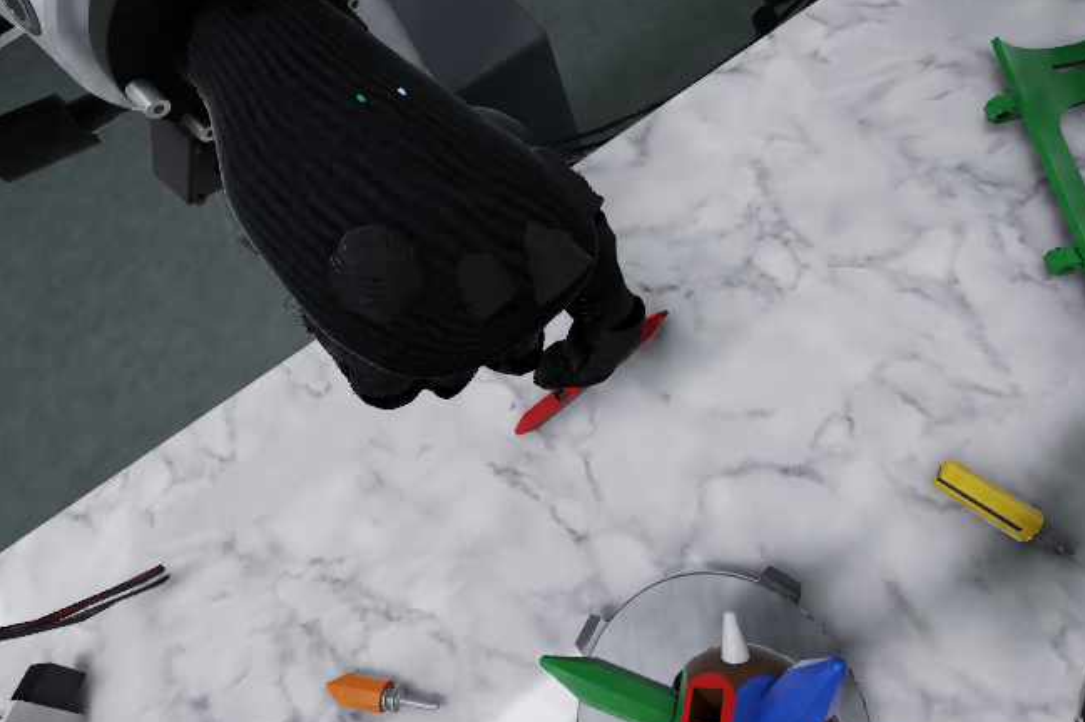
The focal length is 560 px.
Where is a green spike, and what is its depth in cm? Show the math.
Location: (642, 711)
Edge pixels: (540, 659), (675, 715)
Span in the image = sqrt((675 - 540)**2 + (715 - 659)**2) = 146 px
Physical span ~ 4.6 cm
Depth = focal length * physical span / span in the image = 560 * 4.6 / 146 = 17.6 cm
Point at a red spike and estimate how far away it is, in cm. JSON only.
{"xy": [545, 410], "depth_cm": 34.2}
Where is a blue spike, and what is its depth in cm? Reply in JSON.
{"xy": [784, 704], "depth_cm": 14.4}
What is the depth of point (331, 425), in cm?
38.2
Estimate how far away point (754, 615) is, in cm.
26.7
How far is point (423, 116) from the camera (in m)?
0.14
